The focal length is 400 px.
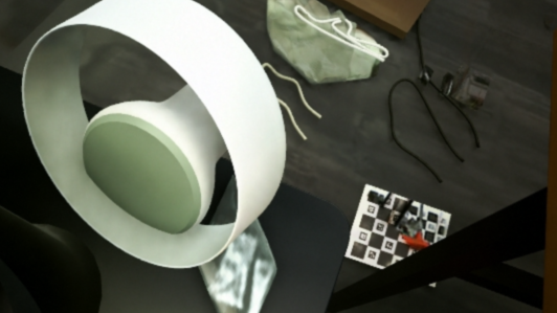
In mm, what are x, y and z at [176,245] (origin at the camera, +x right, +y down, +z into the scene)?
(-37, 33, 145)

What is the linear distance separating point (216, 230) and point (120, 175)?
40mm

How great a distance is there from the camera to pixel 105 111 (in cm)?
13.6

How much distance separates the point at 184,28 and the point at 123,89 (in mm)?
1215

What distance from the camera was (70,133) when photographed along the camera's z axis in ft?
0.48

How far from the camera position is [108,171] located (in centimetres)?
14.5

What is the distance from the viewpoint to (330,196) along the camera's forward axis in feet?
3.78

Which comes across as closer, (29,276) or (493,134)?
(29,276)

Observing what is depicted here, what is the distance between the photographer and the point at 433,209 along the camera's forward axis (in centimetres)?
116.5

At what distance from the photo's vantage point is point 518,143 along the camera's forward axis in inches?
52.12

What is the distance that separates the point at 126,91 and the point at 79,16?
1.20 meters

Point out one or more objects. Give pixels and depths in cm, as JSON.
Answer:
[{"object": "controller", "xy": [132, 149], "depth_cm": 13.6}]

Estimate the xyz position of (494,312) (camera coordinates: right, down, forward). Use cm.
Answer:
(58.0, 41.9, 106.5)

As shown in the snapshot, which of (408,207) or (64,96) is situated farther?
(408,207)

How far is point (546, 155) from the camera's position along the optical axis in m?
1.32

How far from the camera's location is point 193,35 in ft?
0.34

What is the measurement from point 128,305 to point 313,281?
100 millimetres
